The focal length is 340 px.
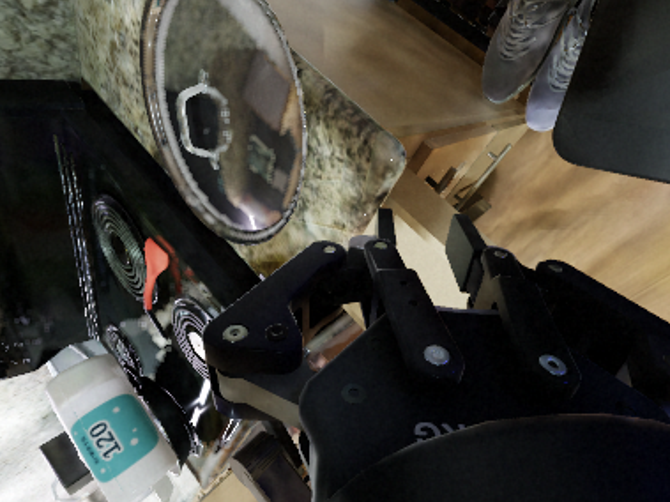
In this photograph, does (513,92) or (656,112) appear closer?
(656,112)

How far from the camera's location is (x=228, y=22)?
35.8 centimetres

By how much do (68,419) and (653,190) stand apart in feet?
4.565

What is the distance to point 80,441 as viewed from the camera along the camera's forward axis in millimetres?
660

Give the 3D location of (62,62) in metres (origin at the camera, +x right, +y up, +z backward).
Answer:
(-0.452, 0.315, -0.620)

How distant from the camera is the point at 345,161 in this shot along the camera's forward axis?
1.089 feet

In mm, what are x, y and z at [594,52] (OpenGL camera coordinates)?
(144, 108, -179)

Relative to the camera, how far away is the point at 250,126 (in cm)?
38.2

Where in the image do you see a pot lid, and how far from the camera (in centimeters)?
(220,99), 39.4 centimeters

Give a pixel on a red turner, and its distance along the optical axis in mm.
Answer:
[154, 267], 544 mm

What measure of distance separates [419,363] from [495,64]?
0.745 meters

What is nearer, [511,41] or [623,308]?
[623,308]

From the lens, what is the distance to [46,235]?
732 millimetres

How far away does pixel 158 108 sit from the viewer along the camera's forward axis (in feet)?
1.698

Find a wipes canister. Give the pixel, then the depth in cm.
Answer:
[106,446], 65.4 cm

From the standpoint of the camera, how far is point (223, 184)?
454 millimetres

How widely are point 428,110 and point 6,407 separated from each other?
1553 mm

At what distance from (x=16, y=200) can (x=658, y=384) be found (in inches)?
33.99

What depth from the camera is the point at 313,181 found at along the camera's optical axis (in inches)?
14.50
